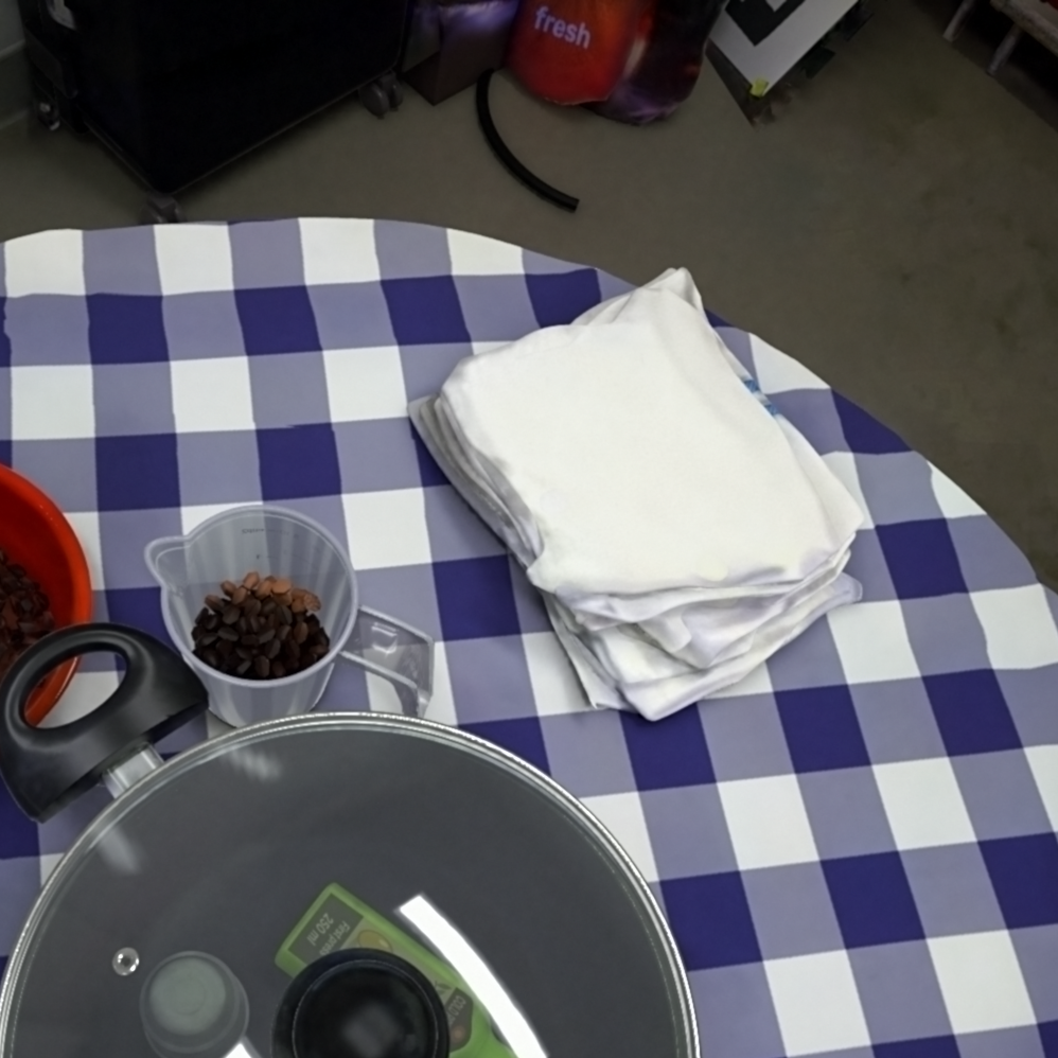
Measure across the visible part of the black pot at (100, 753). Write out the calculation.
True size ≈ 7.9 cm
Edges: (1, 776), (171, 647)
Apparent size = √((171 − 1)² + (776 − 647)²) = 213 px
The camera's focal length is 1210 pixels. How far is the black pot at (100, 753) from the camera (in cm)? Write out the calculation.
Distance = focal length × true size ÷ apparent size = 1210 × 7.9 ÷ 213 = 44.9 cm
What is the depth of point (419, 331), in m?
0.669
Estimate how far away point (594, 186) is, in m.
1.675
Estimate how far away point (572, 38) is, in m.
1.578
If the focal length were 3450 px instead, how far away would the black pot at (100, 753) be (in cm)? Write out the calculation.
Distance = focal length × true size ÷ apparent size = 3450 × 7.9 ÷ 213 = 128.0 cm
